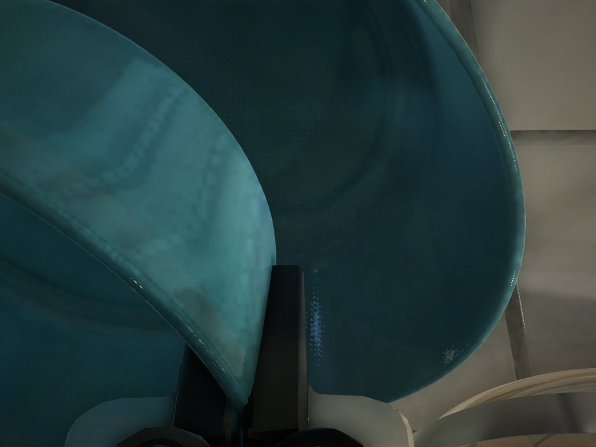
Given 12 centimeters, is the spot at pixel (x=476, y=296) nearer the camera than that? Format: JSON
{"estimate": false}
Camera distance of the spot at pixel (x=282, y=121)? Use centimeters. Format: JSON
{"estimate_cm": 18.4}
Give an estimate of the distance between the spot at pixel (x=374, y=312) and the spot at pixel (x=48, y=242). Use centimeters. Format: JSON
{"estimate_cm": 6.8}
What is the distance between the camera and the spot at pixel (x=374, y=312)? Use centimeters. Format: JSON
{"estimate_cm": 18.9}
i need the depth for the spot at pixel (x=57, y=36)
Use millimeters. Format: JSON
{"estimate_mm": 112}
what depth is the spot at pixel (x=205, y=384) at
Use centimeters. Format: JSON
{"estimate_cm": 10.8}
